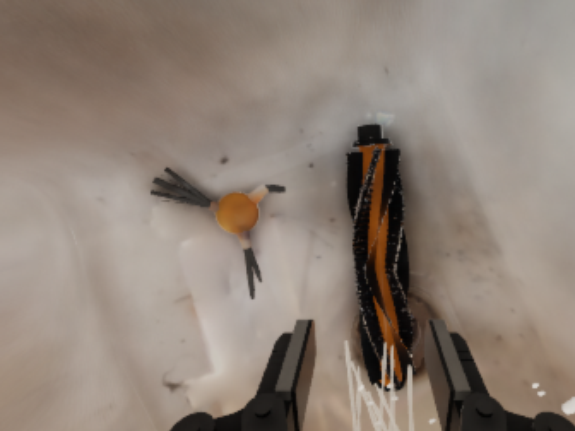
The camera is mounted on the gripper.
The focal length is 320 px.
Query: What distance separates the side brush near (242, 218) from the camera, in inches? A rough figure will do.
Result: Approximately 9 inches
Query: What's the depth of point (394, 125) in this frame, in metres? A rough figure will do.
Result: Approximately 0.20 metres
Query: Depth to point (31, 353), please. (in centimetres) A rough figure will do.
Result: Approximately 23 centimetres
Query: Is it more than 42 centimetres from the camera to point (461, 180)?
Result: No
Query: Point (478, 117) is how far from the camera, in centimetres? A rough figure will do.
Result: Approximately 13 centimetres
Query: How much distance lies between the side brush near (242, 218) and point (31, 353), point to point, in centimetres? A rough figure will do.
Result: Approximately 14 centimetres
